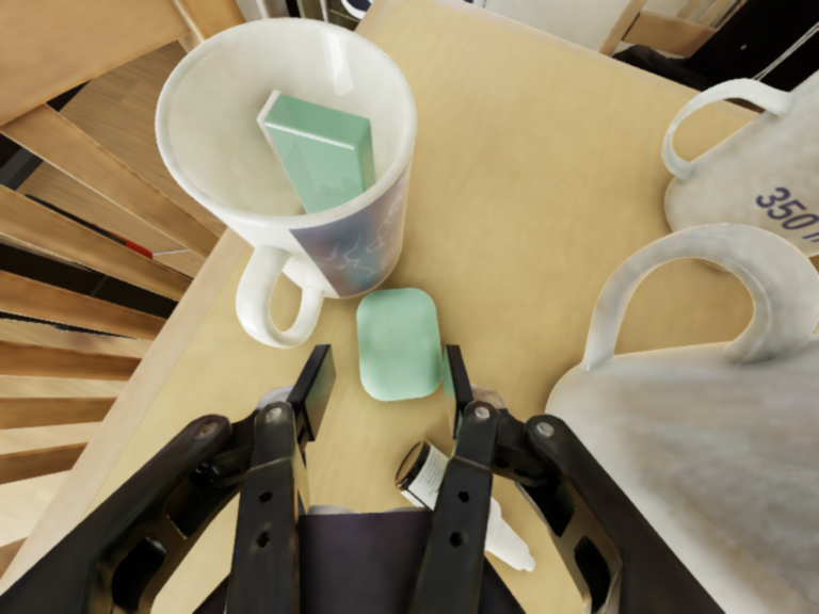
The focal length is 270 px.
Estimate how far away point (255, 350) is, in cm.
15.5
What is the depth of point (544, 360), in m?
0.165
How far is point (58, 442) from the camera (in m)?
0.801
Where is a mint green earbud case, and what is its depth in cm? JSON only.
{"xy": [402, 333], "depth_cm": 14.1}
